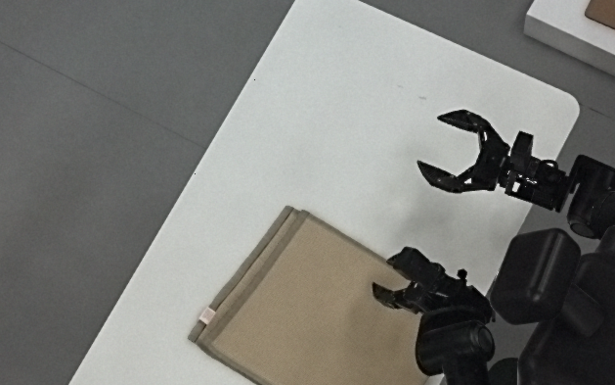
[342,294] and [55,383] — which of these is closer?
[342,294]

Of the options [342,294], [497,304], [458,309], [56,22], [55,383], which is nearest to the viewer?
[497,304]

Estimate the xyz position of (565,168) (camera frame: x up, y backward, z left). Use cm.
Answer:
(5.3, -543.9, -58.2)

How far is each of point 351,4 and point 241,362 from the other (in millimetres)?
782

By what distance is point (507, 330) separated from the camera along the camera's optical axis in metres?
5.273

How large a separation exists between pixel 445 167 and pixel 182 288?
55.2cm

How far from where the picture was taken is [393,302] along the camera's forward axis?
4326mm

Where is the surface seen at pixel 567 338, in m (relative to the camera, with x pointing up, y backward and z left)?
(-0.229, -3.798, -0.409)

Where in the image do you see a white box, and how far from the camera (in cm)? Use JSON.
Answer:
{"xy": [592, 38], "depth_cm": 547.2}

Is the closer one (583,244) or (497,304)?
(497,304)

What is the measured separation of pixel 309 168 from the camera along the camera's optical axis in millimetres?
4568

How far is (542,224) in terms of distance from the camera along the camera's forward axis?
17.653 feet

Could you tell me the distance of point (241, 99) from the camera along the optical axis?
4.631 m

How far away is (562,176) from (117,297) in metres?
1.347

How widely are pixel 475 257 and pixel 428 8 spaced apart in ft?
4.125

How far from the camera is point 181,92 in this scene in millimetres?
5533

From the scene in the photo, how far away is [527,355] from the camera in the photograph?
3802 mm

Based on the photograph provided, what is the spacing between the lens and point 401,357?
439.3 cm
